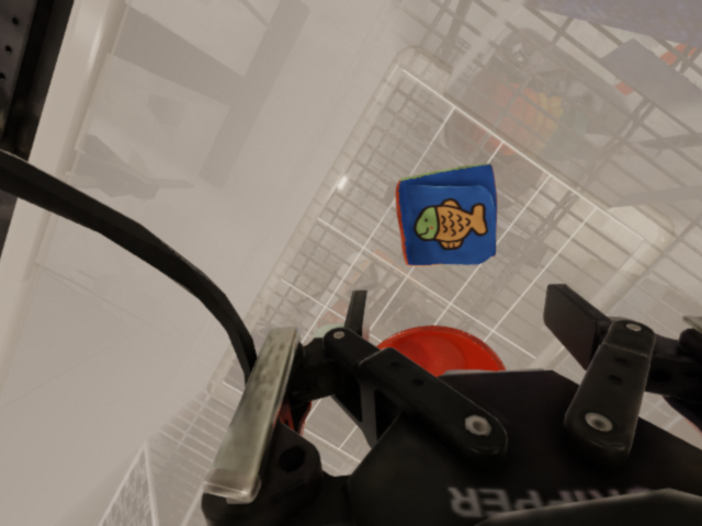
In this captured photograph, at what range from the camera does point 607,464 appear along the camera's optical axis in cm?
6.1

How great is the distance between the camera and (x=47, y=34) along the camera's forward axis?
0.314 m

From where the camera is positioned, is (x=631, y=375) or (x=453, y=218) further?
(x=453, y=218)

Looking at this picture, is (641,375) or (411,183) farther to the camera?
(411,183)

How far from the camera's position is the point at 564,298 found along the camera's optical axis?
130 mm

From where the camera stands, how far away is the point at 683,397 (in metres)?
0.095

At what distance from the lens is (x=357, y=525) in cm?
6.1

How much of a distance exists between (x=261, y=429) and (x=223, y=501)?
0.014 meters

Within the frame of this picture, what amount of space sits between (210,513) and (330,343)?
5.5 cm

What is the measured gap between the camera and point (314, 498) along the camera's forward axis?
69 millimetres

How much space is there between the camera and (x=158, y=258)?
7.2 cm

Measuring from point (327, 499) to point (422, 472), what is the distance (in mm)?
22

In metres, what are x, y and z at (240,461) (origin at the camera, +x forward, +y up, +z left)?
(0.067, -0.040, 0.022)

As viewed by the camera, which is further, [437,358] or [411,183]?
[437,358]

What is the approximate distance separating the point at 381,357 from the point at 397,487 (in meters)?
0.034

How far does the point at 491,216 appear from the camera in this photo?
0.765 ft

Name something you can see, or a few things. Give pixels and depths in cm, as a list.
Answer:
- cube (443,225): 24.2 cm

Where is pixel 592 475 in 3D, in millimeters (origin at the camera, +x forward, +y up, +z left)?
(60, -43, -49)
